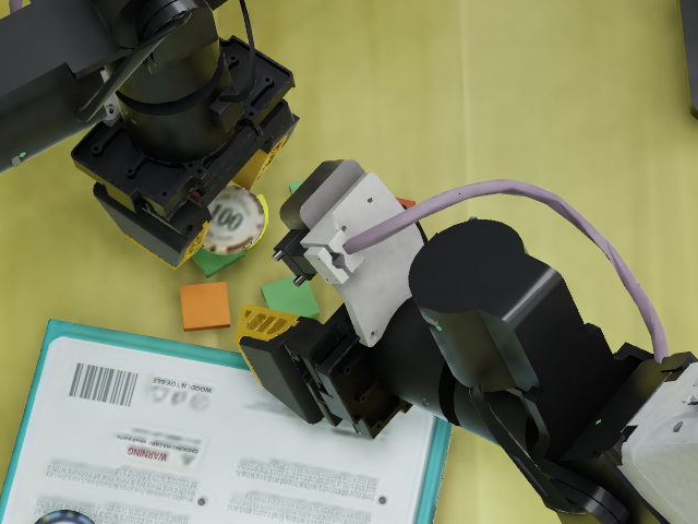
camera to the point at column 627, row 505 distance pls
=> 135 cm
Q: distance between the point at column 400, row 463 and the orange square tile at column 214, row 310?
=> 14 cm
Measure how far the point at column 627, row 505 and the point at column 127, row 260 are from each other.
=> 39 cm
Looking at this photo, what's the depth of the orange square tile at column 214, row 310?
=> 162 cm
